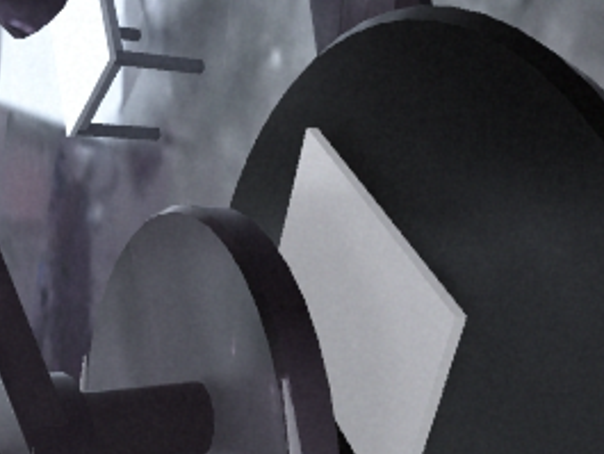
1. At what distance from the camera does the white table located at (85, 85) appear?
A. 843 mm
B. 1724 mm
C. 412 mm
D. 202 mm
B.
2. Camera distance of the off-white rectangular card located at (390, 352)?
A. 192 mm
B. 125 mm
B.
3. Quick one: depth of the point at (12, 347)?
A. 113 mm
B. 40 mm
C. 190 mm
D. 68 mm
A.
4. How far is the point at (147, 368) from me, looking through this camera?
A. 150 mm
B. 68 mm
A.
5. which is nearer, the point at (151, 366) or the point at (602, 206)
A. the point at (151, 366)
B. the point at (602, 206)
B.
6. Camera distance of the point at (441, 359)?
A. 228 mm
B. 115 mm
B.
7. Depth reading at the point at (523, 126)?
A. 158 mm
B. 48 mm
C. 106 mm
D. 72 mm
C.
